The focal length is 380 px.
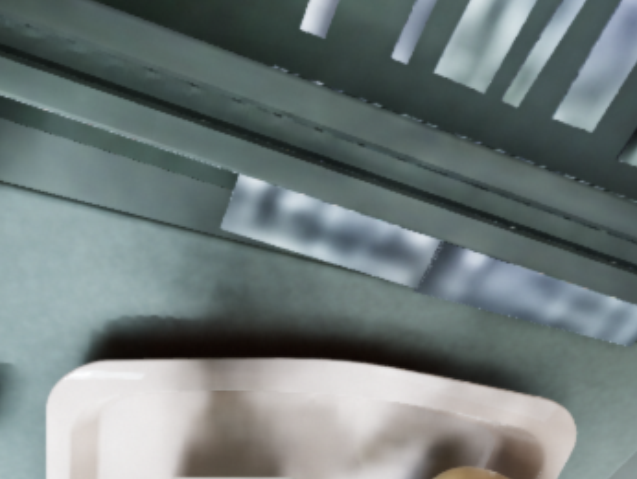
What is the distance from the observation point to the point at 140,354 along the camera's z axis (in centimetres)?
10.2

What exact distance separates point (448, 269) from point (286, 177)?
6.0 centimetres

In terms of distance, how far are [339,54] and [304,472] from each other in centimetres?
12.5

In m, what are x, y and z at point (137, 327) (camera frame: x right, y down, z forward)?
(-0.052, 0.024, 0.098)

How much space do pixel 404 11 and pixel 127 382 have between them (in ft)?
0.353

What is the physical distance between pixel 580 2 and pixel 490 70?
0.021m

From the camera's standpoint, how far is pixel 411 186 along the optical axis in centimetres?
8.6

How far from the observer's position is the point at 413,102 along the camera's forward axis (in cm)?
9.5

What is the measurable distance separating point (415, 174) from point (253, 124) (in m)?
0.035

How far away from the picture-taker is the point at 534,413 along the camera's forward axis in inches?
5.00

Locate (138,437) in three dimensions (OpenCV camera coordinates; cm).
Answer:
(-5.7, 6.0, 11.0)

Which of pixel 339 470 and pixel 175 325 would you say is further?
pixel 339 470

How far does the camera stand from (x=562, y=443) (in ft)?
0.440

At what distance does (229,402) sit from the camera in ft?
0.369

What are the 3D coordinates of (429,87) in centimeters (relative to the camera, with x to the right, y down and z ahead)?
(2.2, -3.5, 9.5)

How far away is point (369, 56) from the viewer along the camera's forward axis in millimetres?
88

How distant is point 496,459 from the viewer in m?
0.145

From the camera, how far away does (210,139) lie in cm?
6.6

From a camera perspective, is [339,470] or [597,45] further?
[339,470]
